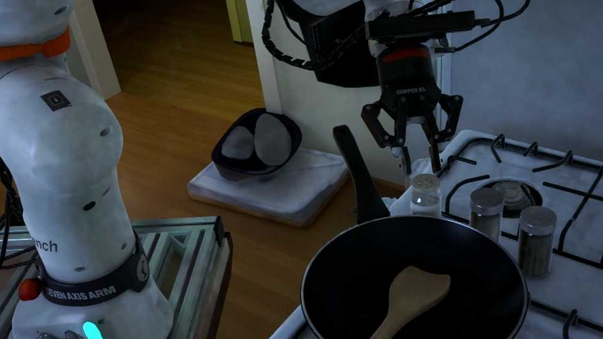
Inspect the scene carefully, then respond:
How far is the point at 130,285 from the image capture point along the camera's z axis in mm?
779

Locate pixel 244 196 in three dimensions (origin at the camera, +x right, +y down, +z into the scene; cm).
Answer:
(-23.1, 11.1, 261.7)

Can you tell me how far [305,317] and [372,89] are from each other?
1771mm

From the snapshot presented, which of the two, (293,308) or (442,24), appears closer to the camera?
(442,24)

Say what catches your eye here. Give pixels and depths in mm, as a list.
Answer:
- shaker [539, 260]: 842 mm
- wooden utensil [420, 291]: 803 mm
- stove grate [534, 145]: 1071 mm

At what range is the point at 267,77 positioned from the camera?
2.751 metres

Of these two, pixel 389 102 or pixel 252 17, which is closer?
pixel 389 102

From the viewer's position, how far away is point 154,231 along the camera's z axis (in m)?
1.062

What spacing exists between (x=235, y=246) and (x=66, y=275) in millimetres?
1716

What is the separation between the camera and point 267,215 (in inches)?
100.18

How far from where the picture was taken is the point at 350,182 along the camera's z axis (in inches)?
106.26

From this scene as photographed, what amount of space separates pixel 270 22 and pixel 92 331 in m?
0.445

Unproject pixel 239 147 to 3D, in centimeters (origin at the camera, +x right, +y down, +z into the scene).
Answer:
(-25.3, -9.1, 263.9)

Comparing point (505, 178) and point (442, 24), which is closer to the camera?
point (442, 24)

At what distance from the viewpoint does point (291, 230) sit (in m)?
2.486

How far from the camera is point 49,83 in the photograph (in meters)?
0.615

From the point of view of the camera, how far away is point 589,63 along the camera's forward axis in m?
1.072

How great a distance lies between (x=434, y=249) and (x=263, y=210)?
1.707 m
